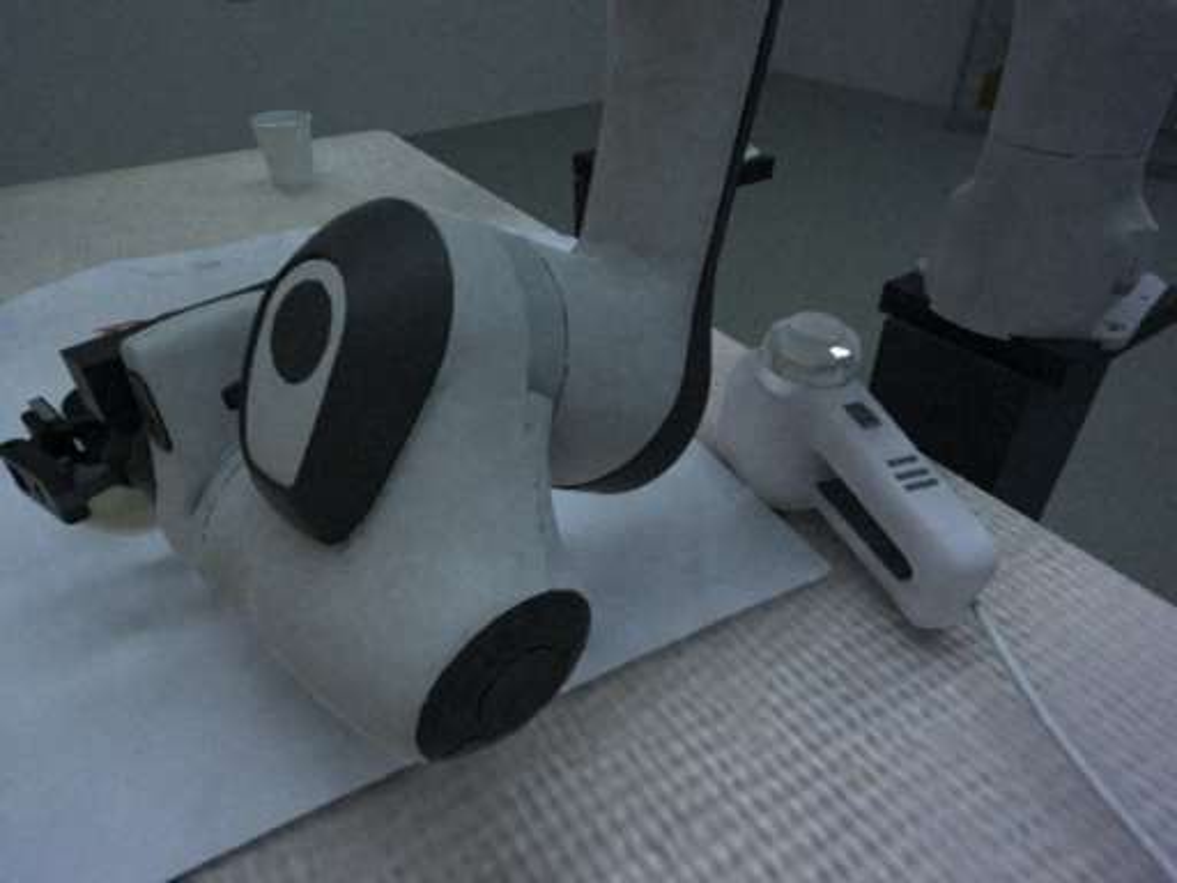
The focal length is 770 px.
Query: hey which is further back, the white power cord or the white cup
Result: white cup
Query: For a two-finger grasp, how wide is the white cup (cm)? Number only.
Result: 5.9
Query: Guess the length of the white cup. [cm] Number only.
Result: 10.5
